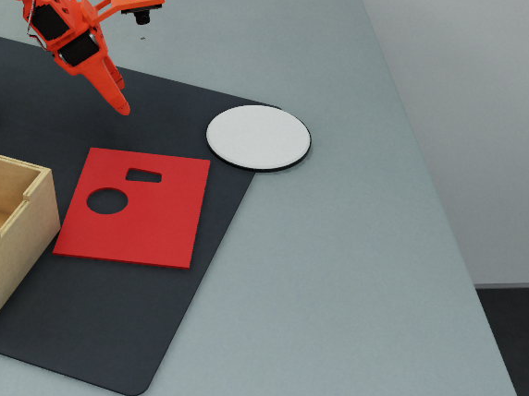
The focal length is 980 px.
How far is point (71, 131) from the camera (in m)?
0.988
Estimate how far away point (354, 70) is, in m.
1.128
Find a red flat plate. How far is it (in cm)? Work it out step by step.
Location: (161, 208)
Opposite edges: (71, 200), (199, 215)
Apparent span = sqrt((199 - 71)^2 + (215 - 200)^2) = 129 px
True span: about 11.8 cm
Depth = focal length * true span / apparent span = 980 * 11.8 / 129 = 89.6 cm
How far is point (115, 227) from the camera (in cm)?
87.7
